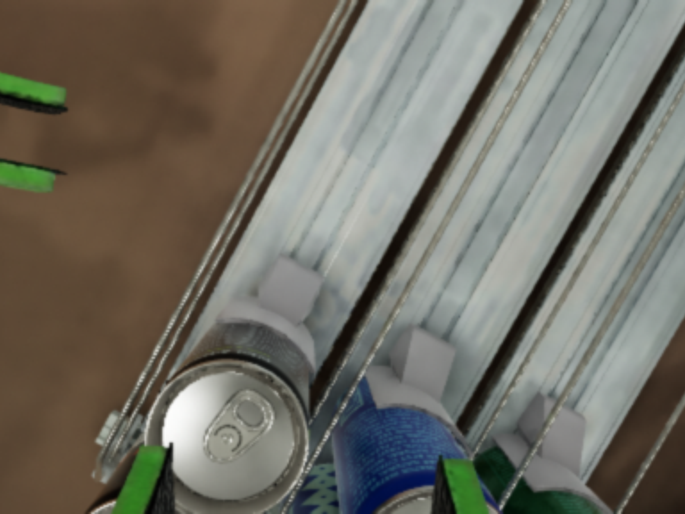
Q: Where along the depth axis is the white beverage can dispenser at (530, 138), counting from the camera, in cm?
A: Roughly 31.7 cm.
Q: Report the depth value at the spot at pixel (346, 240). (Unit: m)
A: 0.315 m, roughly.
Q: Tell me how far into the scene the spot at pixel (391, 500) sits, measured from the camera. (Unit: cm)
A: 18.7 cm, roughly.
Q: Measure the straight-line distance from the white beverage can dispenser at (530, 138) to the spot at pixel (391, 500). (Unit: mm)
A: Estimated: 200 mm.
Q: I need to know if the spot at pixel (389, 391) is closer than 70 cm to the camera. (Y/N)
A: Y
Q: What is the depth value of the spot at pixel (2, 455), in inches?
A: Close to 12.7 in.
